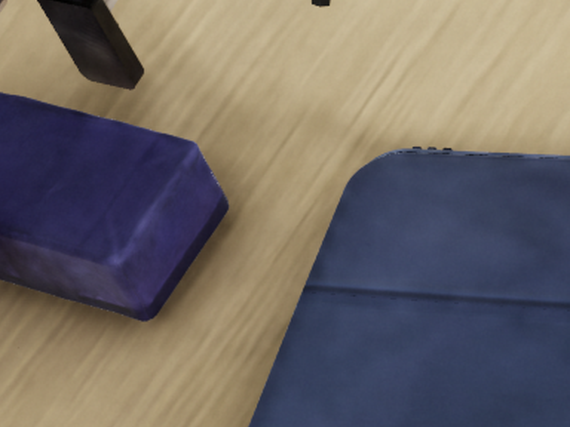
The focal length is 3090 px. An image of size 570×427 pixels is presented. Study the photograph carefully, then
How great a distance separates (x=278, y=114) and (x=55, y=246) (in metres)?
0.090

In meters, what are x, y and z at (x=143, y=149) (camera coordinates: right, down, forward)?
(-0.042, -0.019, 0.924)

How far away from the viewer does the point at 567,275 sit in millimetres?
858

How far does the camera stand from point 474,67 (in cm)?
94.2

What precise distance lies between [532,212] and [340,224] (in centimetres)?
5.8

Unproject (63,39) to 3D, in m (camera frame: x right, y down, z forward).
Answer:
(-0.068, -0.054, 0.952)

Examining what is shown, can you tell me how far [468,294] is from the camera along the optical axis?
0.866 m

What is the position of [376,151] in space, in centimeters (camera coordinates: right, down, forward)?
(2.8, -1.9, 93.3)

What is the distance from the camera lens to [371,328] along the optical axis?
2.853 feet

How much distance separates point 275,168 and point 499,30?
81mm

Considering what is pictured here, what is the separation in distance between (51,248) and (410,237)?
0.108 metres

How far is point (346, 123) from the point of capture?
946mm

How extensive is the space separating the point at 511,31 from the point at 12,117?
0.510 ft

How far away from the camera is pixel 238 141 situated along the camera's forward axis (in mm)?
957

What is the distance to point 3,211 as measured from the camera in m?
0.928

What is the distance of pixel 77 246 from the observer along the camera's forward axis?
2.977 ft

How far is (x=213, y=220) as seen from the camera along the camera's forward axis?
3.054 ft
